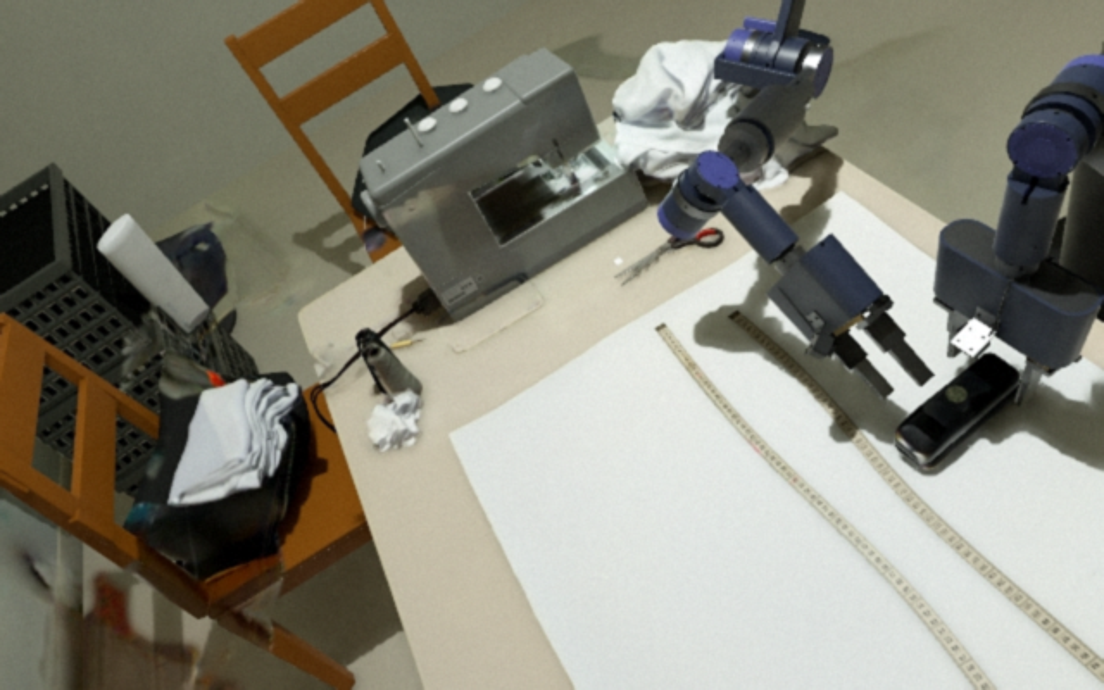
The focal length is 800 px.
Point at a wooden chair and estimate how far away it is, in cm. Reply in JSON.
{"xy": [316, 94], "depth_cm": 217.3}
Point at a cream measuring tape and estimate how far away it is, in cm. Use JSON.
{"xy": [870, 452], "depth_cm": 93.1}
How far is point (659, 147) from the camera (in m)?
1.254
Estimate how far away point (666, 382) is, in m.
1.103
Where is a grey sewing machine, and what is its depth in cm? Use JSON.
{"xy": [499, 133], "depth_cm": 116.7}
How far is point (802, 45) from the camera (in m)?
1.125
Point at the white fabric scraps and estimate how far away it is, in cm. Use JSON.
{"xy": [388, 416], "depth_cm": 121.7}
